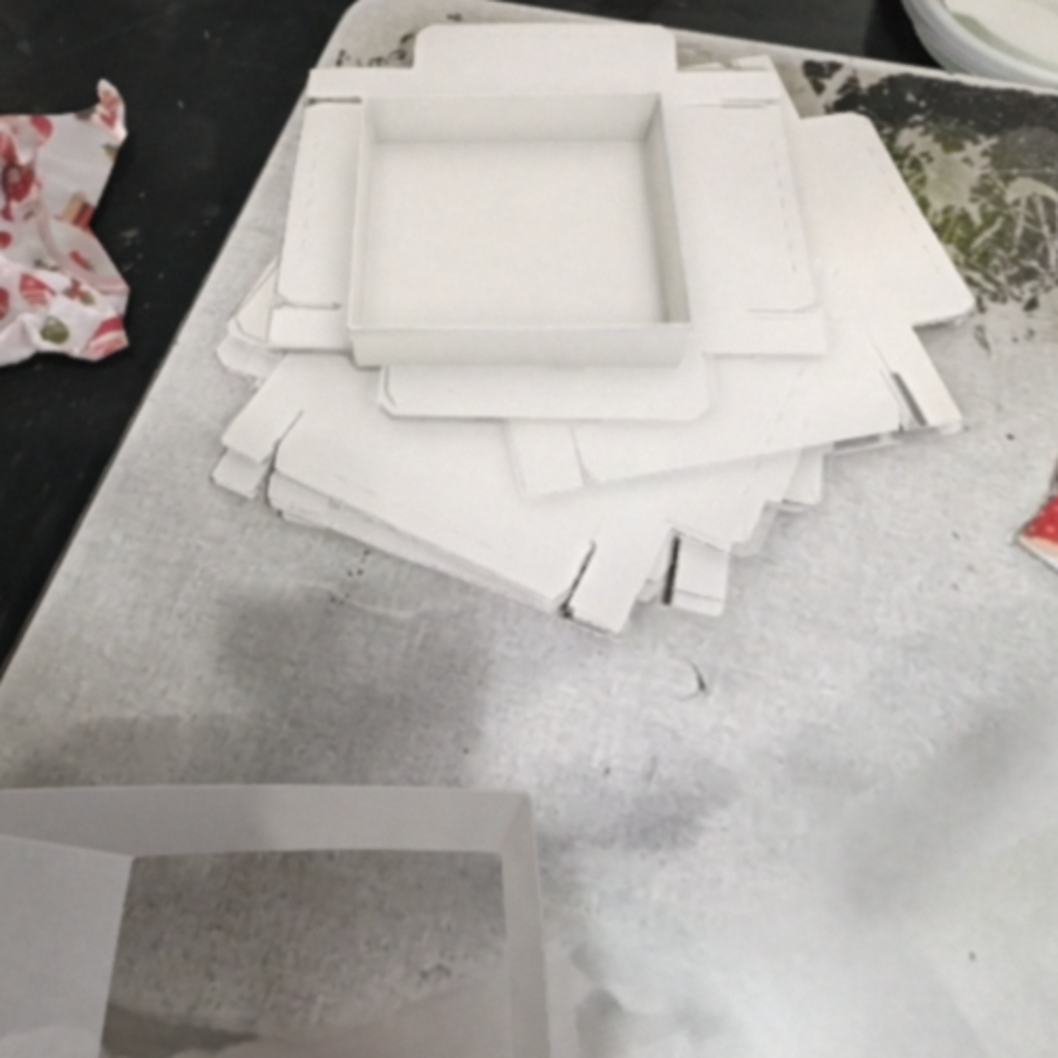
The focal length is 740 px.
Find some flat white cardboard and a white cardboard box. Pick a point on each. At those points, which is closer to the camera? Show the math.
Flat white cardboard: pixel (467, 481), depth ≈ 22.2 cm
White cardboard box: pixel (519, 176), depth ≈ 26.0 cm
Depths: 22.2 < 26.0
Closer: flat white cardboard
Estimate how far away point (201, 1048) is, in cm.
17.3
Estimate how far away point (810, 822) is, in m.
0.19
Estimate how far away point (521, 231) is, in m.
0.25
